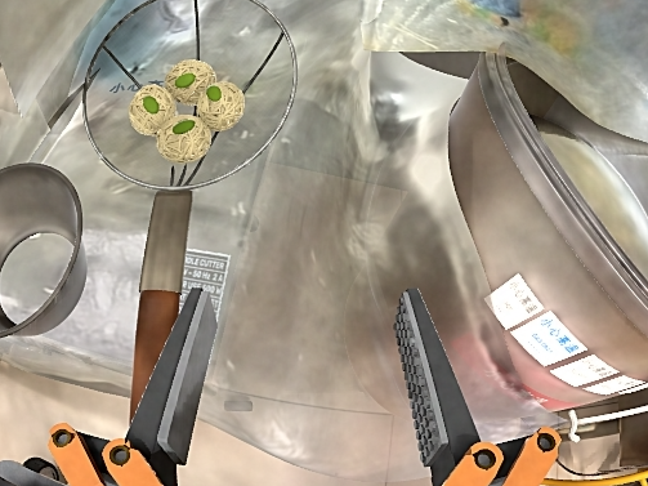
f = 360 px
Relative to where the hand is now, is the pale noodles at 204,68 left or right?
I'm going with left.
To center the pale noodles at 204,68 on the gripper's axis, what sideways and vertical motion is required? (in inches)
It's 4.4 in to the left and 2.1 in up in the gripper's frame.
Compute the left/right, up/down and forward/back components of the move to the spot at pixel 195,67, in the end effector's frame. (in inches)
Measured from the fingertips in the gripper's own frame, the spot at pixel 195,67 lies 4.8 in to the left, 2.2 in up and 10.7 in forward.
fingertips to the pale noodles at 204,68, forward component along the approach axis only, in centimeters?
27.7 cm forward.
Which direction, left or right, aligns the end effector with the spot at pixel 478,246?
Right, judging by the image.
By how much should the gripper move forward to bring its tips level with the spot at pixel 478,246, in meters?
Around 0.163 m to go.
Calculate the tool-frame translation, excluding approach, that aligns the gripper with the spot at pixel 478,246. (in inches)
Aligning the claw with the spot at pixel 478,246 in the end effector's frame takes 6.8 in to the right and 4.0 in down.
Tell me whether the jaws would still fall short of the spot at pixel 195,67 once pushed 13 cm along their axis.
yes
